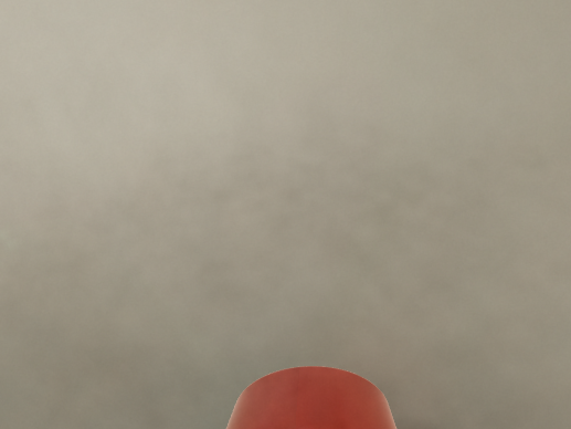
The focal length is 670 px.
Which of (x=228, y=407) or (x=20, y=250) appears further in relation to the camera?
(x=20, y=250)

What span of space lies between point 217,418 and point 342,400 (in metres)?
0.109

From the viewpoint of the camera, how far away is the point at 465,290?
0.248 metres

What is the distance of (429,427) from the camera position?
0.246 metres

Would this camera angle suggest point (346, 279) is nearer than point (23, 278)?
Yes

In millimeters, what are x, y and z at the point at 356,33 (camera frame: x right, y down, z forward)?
(28, -72, 267)

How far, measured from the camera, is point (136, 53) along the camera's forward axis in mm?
285

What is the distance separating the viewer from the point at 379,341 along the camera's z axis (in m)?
0.253

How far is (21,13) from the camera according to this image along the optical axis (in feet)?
0.979

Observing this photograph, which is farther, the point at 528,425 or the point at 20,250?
the point at 20,250

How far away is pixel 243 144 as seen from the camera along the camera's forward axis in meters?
0.272

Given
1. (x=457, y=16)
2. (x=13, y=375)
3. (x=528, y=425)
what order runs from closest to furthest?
(x=528, y=425), (x=457, y=16), (x=13, y=375)

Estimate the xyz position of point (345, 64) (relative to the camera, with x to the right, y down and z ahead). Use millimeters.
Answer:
(24, -60, 267)

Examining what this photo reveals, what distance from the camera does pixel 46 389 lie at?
277 millimetres

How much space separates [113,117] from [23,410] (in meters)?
0.126

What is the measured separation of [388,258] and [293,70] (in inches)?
3.33

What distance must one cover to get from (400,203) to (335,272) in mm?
37

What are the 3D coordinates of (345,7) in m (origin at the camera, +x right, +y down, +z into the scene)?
(0.024, -0.083, 0.269)

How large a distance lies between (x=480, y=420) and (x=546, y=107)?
0.119 meters

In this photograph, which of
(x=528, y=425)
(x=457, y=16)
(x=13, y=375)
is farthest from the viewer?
(x=13, y=375)

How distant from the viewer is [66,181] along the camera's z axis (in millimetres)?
285

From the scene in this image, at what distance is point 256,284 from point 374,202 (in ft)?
0.185

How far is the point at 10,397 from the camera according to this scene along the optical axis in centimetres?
28.0
